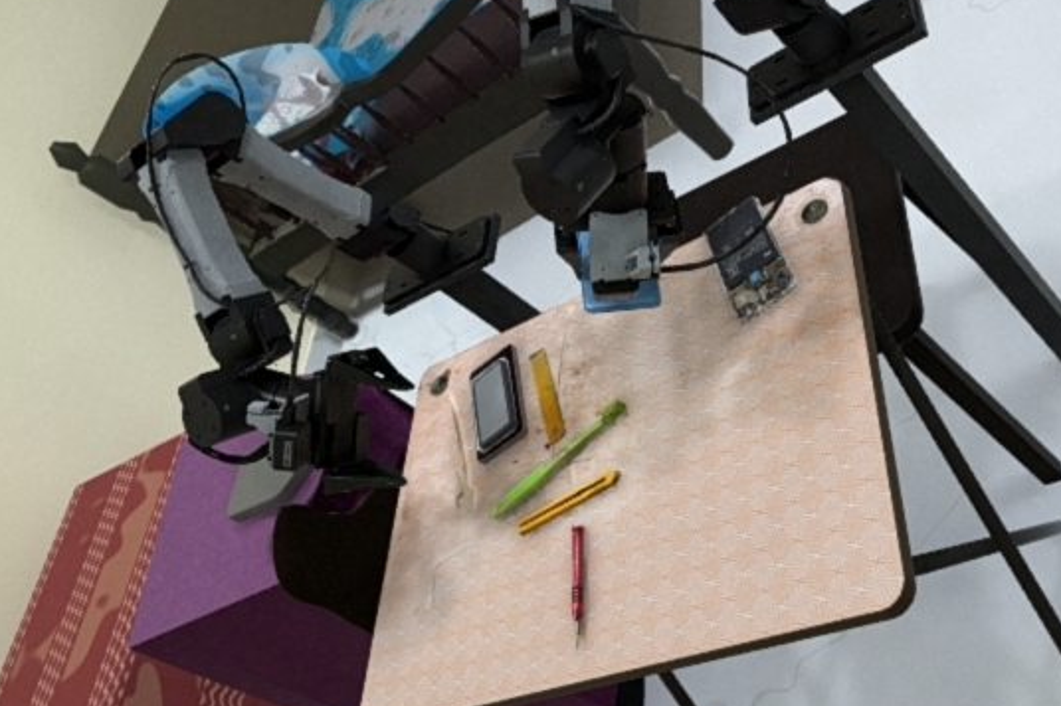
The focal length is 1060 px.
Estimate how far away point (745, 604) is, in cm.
87.6
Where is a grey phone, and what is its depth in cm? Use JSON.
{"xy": [499, 392], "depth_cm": 121.2}
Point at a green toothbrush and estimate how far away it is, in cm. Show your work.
Location: (606, 418)
Endpoints: (493, 517), (621, 403)
Apparent size = √((621 - 493)² + (517 - 403)²) = 171 px
Physical size ≈ 18.8 cm
Depth = focal length · physical size / apparent size = 1060 · 18.8 / 171 = 116.5 cm
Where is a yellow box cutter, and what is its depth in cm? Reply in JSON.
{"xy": [577, 497], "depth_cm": 106.2}
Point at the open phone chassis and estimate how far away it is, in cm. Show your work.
Location: (763, 283)
Endpoints: (726, 295), (785, 255)
Apparent size = √((785 - 726)² + (295 - 255)²) = 71 px
Physical size ≈ 7.3 cm
Depth = focal length · physical size / apparent size = 1060 · 7.3 / 71 = 109.0 cm
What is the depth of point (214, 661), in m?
1.501
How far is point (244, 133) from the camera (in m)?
1.240
